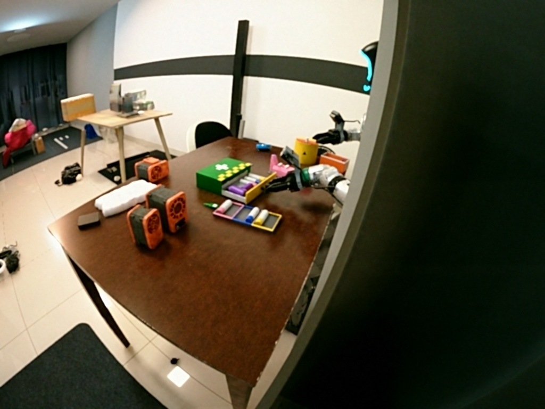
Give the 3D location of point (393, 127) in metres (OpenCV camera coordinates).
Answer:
(0.140, -0.090, 0.238)

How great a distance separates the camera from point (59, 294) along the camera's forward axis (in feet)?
3.168

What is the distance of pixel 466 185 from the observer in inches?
8.45

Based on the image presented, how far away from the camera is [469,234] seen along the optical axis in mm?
231

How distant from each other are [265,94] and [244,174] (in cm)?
153.6

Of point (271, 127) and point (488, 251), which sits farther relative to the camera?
point (271, 127)

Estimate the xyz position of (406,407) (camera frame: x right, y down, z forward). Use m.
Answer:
(0.401, 0.604, 0.432)

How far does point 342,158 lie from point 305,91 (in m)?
1.100

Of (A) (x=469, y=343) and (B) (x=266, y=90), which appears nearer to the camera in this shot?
(A) (x=469, y=343)

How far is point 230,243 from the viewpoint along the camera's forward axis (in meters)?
0.555

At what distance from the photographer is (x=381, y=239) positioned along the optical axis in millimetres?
302

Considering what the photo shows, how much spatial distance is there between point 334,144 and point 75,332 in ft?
5.248

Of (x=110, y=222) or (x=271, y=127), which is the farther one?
(x=271, y=127)

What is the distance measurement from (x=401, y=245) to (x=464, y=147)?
0.156m

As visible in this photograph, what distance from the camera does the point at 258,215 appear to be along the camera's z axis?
65.2 cm

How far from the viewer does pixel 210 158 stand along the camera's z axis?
3.355 feet

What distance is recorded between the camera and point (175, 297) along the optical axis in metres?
0.399
